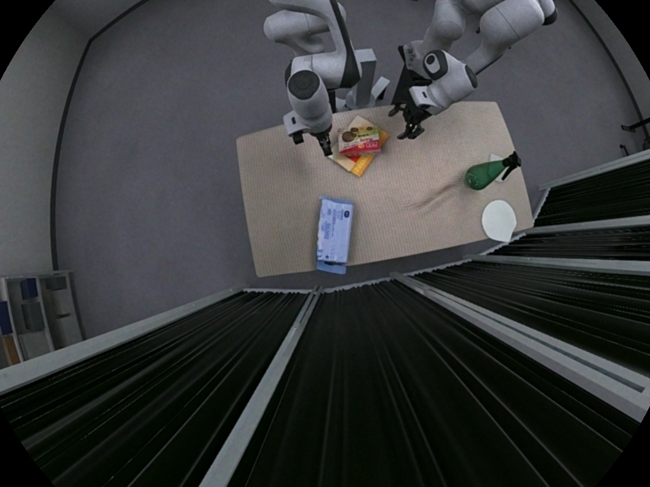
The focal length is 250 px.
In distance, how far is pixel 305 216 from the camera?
35.45 inches

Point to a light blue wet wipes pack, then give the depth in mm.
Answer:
(338, 251), 824 mm

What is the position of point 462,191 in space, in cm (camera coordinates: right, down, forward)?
(53.6, -20.4, 86.2)

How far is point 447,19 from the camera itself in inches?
19.02

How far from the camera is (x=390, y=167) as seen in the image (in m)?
0.883

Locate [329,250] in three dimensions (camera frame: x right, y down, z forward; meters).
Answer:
(0.014, 0.024, 0.826)

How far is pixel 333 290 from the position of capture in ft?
4.850

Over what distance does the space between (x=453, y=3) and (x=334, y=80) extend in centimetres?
57.3

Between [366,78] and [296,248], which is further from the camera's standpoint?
[366,78]

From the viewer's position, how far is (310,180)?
0.901 m

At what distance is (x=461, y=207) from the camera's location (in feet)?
2.832

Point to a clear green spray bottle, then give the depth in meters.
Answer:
(479, 172), 0.727 meters

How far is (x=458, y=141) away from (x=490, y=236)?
16.12 inches

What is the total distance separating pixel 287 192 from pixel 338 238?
0.867ft

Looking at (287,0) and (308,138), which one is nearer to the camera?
(287,0)

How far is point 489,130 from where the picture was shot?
855mm

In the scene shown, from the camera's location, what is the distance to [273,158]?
91.1cm

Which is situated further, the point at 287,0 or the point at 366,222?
the point at 366,222

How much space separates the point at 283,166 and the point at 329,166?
0.173m
